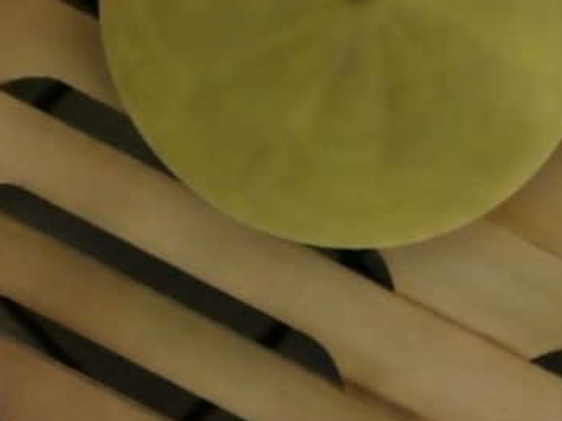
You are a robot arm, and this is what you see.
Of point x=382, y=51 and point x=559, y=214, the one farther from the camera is point x=559, y=214.
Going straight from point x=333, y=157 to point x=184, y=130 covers 1.6 centimeters.
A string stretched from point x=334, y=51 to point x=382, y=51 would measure 0.5 centimeters.
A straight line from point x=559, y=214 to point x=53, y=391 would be 6.7 centimeters long.
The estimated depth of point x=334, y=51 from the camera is 13.9 centimeters.
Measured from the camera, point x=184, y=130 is 14.8 centimeters away.
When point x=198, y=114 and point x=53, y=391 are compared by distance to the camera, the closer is point x=198, y=114.
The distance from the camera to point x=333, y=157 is 14.3 centimeters.
